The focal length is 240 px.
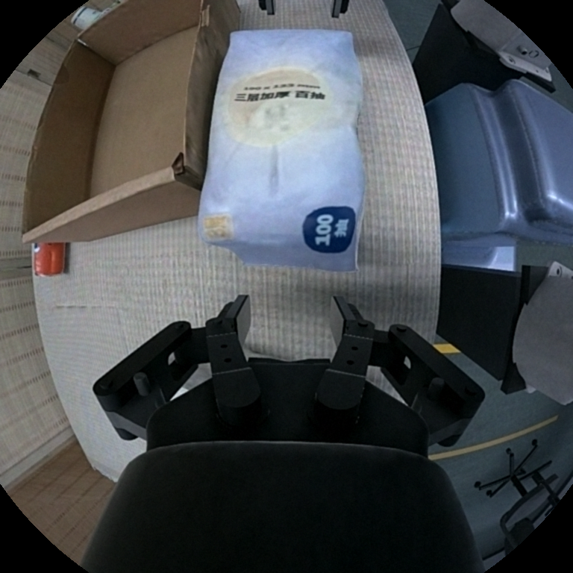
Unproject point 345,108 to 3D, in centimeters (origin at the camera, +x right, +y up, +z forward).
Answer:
(3.6, 10.7, 11.4)

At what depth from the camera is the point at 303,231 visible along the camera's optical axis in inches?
5.00

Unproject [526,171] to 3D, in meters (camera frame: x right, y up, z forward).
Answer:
(0.328, 0.157, 0.180)

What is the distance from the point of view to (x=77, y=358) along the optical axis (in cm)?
30.6

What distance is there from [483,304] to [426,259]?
171mm

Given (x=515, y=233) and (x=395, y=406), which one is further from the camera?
(x=515, y=233)

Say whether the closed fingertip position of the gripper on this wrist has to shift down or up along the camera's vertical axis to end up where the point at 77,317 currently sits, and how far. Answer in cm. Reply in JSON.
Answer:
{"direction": "down", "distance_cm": 3.6}

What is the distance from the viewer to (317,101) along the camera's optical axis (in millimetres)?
116

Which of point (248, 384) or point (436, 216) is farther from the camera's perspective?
point (436, 216)

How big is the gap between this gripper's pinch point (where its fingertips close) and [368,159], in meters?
0.174

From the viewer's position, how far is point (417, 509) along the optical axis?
1.6 centimetres

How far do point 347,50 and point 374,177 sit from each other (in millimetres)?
126

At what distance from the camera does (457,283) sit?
1.148ft

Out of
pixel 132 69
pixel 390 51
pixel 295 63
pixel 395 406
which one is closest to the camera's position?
pixel 395 406

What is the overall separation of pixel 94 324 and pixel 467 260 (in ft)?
3.016

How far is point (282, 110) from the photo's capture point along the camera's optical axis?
11.6 centimetres

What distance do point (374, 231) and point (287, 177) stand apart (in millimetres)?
130

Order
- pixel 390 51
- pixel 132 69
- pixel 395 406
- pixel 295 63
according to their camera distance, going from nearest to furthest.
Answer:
1. pixel 395 406
2. pixel 295 63
3. pixel 390 51
4. pixel 132 69

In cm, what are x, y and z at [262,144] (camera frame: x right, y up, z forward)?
(-1.3, 8.0, 11.8)

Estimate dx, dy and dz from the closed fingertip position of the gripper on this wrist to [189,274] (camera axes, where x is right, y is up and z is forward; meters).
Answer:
(-0.109, 0.029, 0.096)

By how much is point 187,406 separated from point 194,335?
5.1 cm

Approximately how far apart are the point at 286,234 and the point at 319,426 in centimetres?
9.8

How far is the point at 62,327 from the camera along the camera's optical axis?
0.304 metres

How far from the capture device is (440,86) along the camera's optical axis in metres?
0.278

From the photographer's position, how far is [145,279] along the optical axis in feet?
0.849

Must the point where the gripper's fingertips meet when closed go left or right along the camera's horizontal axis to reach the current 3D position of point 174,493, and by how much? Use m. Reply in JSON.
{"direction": "left", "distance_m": 0.015}

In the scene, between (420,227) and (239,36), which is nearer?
(239,36)
